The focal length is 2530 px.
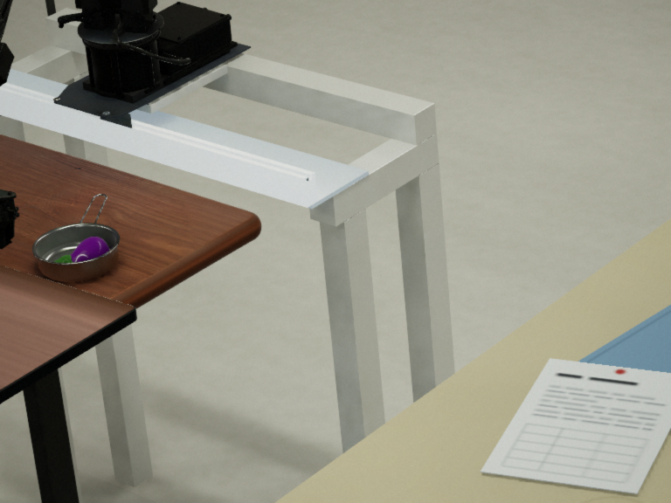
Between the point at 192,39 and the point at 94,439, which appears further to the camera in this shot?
the point at 94,439

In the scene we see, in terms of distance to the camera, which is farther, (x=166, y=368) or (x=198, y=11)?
(x=166, y=368)

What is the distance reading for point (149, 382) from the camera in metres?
3.955

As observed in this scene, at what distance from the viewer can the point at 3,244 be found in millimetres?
2783

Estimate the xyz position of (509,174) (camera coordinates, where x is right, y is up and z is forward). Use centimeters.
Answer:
(31.0, 13.7, 449.8)

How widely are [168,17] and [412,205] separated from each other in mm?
406

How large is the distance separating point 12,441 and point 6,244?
3.565 ft

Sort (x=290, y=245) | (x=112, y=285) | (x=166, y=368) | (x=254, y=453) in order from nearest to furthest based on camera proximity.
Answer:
(x=112, y=285) < (x=254, y=453) < (x=166, y=368) < (x=290, y=245)

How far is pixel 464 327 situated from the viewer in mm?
4025

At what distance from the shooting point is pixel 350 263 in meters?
2.971

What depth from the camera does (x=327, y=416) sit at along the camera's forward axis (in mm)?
3818

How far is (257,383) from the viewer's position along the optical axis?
154.47 inches

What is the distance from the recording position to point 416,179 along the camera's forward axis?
3039mm

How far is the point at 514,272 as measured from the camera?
4173 mm

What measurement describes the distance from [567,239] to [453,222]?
0.697 feet

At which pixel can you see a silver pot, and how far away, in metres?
(69, 234), 2.852 metres

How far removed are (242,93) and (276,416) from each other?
2.598ft

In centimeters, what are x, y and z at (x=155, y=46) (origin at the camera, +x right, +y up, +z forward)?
(-22.0, 25.1, 309.8)
